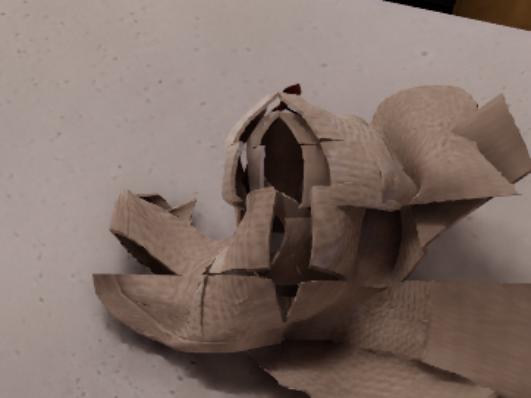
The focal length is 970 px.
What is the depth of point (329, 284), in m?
0.441
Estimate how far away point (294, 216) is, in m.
0.467
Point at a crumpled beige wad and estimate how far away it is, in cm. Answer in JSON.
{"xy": [373, 350], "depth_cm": 47.3}
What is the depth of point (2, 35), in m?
0.614
